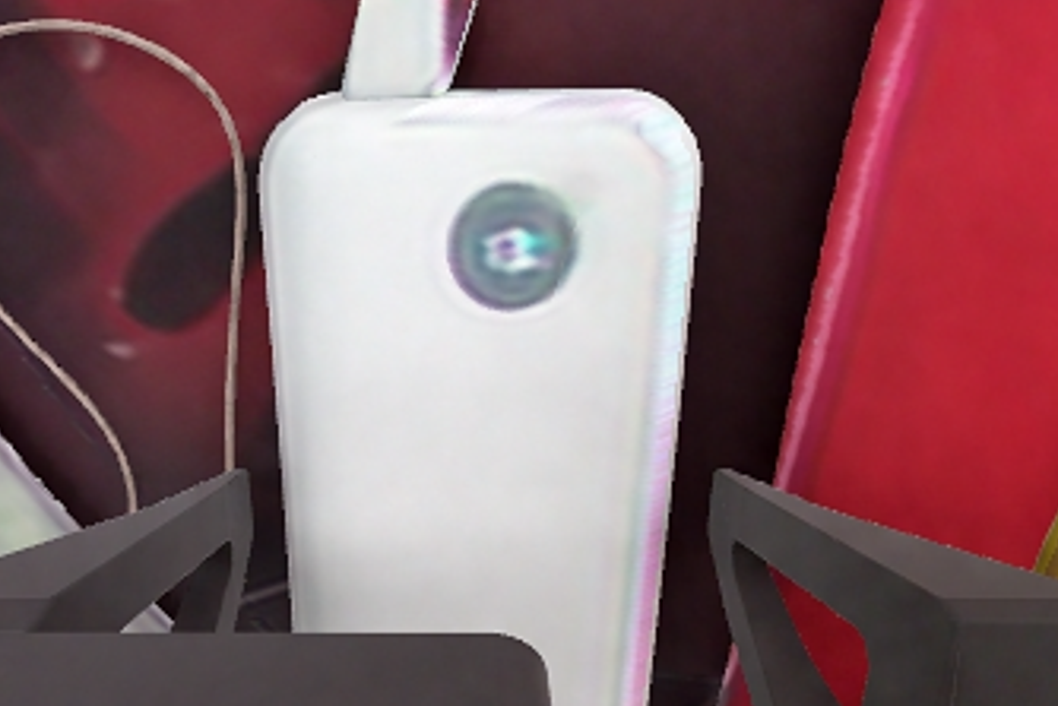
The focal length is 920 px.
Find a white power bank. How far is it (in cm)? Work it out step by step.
Location: (460, 311)
Endpoints: (273, 364), (680, 403)
Size in pixels = √((680 − 273)² + (403 − 364)²) = 409 px
Actual size ≈ 7.0 cm
Depth = focal length × actual size ÷ size in pixels = 920 × 7.0 ÷ 409 = 15.7 cm
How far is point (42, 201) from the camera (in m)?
0.167
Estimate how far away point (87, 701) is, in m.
0.086
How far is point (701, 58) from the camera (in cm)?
15.7
